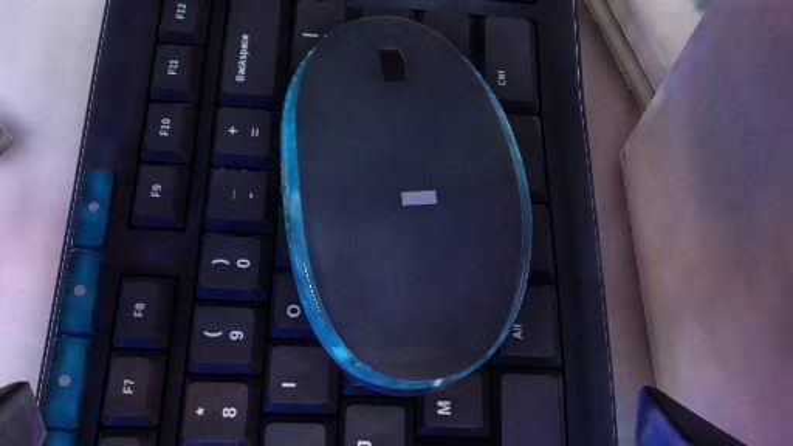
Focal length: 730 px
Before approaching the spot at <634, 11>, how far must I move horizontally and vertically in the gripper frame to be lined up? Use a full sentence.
The in-plane displacement from the gripper axis to the spot at <634, 11> amounts to 100 mm to the right and 39 mm up.
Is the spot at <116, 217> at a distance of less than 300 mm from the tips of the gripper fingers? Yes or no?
Yes.
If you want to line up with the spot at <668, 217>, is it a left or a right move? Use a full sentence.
The lateral correction needed for the spot at <668, 217> is to the right.
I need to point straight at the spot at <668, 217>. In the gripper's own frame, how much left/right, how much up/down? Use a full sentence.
In gripper coordinates, pointing the fingers straight at the spot at <668, 217> calls for a shift of 98 mm to the right and 21 mm down.
